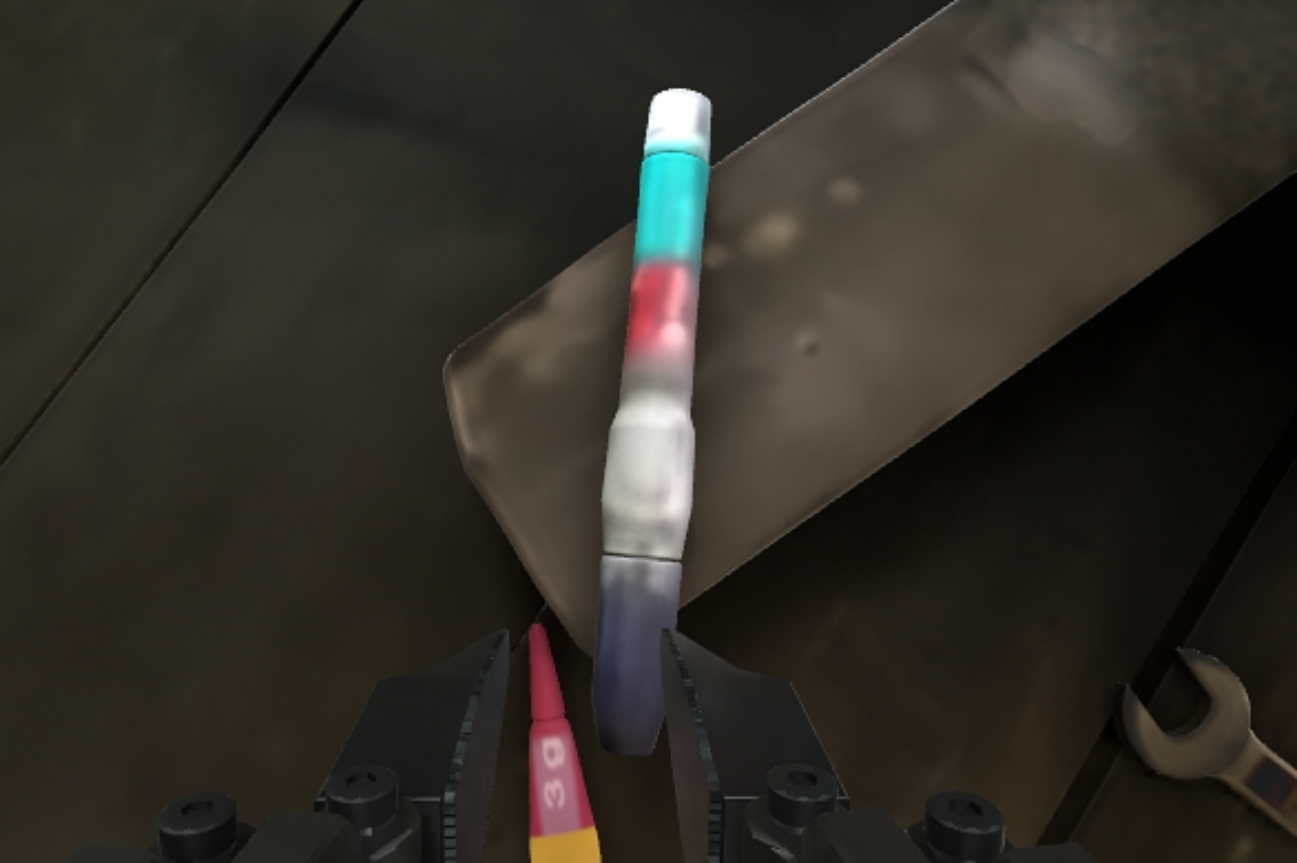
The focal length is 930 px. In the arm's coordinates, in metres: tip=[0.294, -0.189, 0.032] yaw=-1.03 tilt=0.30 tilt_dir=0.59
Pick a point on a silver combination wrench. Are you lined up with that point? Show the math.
Silver combination wrench: at (1211, 731)
Where the gripper would land: (588, 626)
Gap right in the image ≈ 0.164 m
Gap up in the image ≈ -0.032 m
Image right, in the arm's axes = (cos(yaw), sin(yaw)) = (cos(-1.03), sin(-1.03)) = (0.515, -0.857)
Image up, in the arm's axes = (-sin(yaw), cos(yaw)) = (0.857, 0.515)
Move = gap right * image right + gap up * image up = 0.164 * (0.515, -0.857) + (-0.032) * (0.857, 0.515) = (0.057, -0.157) m
Goal = tip + move = (0.294, -0.189) + (0.057, -0.157) = (0.351, -0.346) m
Length of the move = sqrt(0.057^2 + (-0.157)^2) = 0.167 m
Lined up (within 0.02 m)? 0.167 >= 0.02, so no
